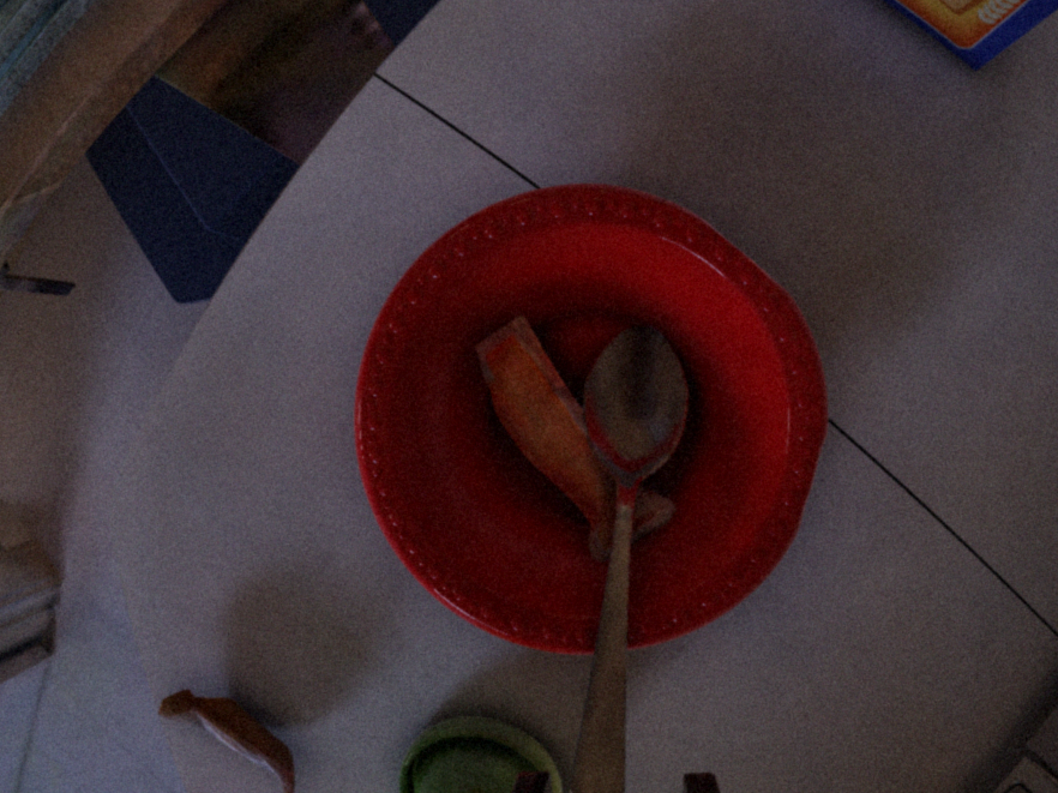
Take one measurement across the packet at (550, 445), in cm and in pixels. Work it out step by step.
True size: about 2.3 cm
Endpoints: (529, 459), (584, 425)
Size in the image = sqrt((584 - 529)^2 + (459 - 425)^2) = 65 px
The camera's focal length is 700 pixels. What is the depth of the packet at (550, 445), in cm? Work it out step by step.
Distance from the camera = focal length * true size / size in the image = 700 * 2.3 / 65 = 24.8 cm
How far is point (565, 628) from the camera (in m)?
0.222
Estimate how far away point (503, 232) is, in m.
0.204
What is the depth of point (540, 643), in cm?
22.2
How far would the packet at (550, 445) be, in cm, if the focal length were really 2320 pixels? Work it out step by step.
Distance from the camera = focal length * true size / size in the image = 2320 * 2.3 / 65 = 82.1 cm
